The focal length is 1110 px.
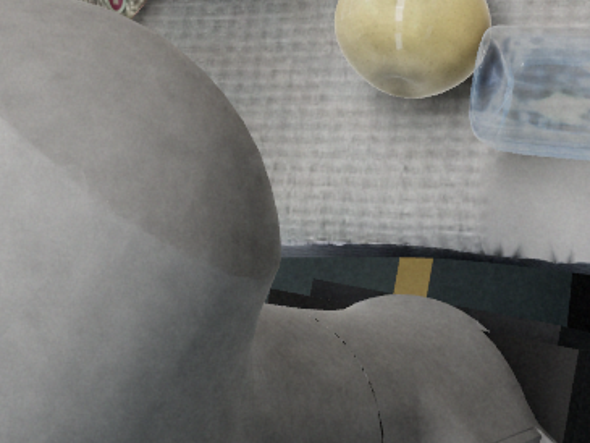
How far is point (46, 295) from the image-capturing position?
0.20m

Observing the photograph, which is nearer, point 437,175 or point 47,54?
point 47,54

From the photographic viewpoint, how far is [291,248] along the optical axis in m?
0.63

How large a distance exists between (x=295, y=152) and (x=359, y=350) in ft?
0.70

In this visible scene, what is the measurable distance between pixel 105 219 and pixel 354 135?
412 millimetres

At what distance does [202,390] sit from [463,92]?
0.37 m

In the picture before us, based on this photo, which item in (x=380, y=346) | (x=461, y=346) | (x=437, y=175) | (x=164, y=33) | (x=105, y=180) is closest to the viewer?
(x=105, y=180)

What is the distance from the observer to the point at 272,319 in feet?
1.27

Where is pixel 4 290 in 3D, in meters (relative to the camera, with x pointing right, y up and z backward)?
(-0.053, -0.012, -0.203)

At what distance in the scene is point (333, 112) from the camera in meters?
0.62

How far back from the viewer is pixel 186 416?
24.3cm

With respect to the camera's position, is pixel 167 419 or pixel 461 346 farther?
pixel 461 346

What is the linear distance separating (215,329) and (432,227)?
0.36m

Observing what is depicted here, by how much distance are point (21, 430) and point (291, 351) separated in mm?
169

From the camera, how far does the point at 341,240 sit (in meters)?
0.60

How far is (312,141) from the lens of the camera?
2.034ft

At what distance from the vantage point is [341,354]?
413mm

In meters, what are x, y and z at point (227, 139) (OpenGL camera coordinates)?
(-0.014, 0.017, -0.232)

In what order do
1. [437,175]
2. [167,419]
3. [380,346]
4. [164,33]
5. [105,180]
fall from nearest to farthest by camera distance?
[105,180], [167,419], [380,346], [437,175], [164,33]

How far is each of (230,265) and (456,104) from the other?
37.8 cm

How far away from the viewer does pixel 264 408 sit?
32.0 cm

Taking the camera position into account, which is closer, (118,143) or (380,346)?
(118,143)

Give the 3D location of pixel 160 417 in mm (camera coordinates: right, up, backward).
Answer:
(-28, -41, -233)
